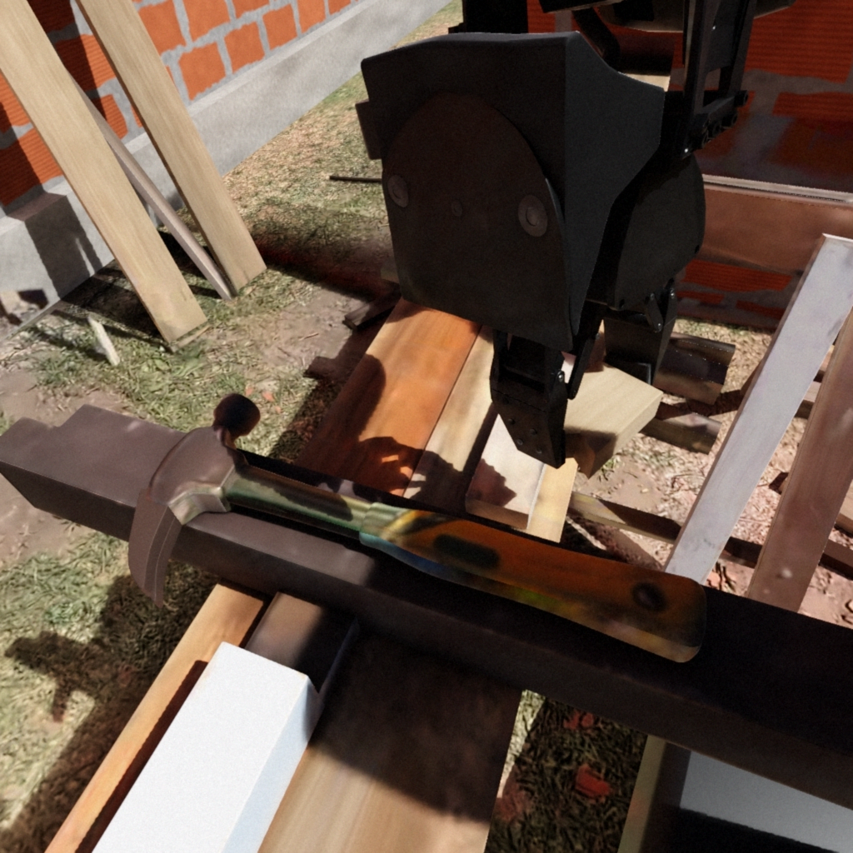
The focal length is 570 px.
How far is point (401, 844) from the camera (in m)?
0.298
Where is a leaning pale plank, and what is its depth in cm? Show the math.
Pixel: (77, 151)
Opposite edges: (67, 181), (114, 155)
Span in the image = √((114 − 67)² + (181 − 155)²) = 54 px
True span ≈ 13.8 cm
Distance = focal length × true span / span in the image = 570 × 13.8 / 54 = 145.7 cm
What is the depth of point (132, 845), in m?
0.259
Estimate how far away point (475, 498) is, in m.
0.413
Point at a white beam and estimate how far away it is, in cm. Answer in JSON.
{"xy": [220, 782], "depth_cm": 27.3}
